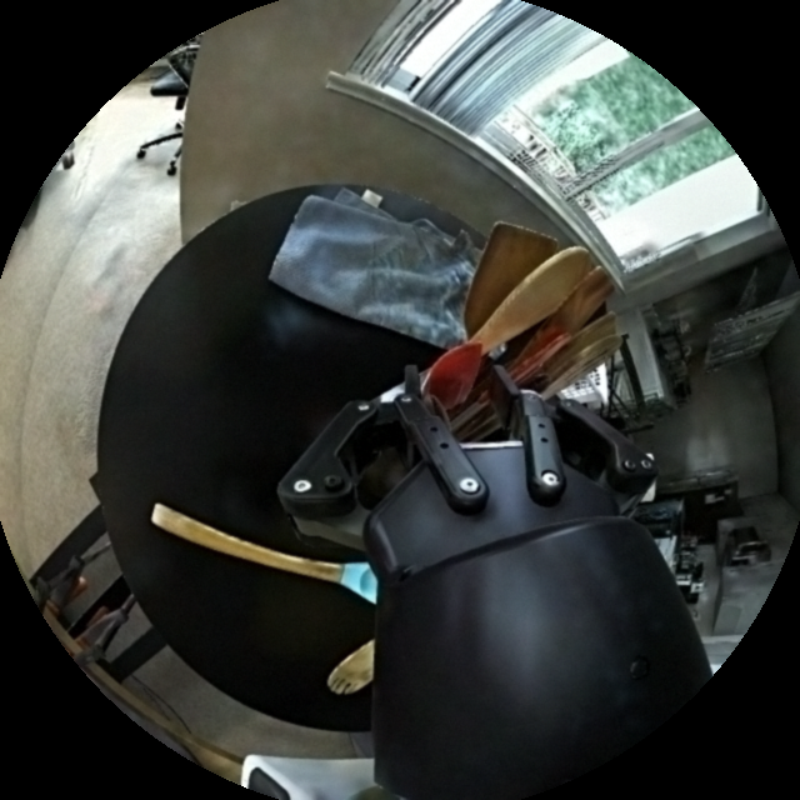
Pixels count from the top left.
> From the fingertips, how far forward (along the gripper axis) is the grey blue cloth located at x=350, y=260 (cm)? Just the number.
27.3
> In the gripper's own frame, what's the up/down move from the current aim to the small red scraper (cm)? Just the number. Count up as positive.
-0.9
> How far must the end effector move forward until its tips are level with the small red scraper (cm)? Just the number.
1.5
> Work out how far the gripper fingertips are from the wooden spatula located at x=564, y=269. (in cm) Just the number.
10.0
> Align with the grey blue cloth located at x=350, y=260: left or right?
left
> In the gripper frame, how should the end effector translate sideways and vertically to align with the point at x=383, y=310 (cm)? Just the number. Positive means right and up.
-5.6, -1.3
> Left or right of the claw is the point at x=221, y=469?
left
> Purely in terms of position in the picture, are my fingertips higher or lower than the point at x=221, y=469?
higher
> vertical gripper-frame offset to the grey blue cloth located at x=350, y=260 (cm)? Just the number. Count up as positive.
+5.7
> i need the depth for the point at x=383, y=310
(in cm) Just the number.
38.4
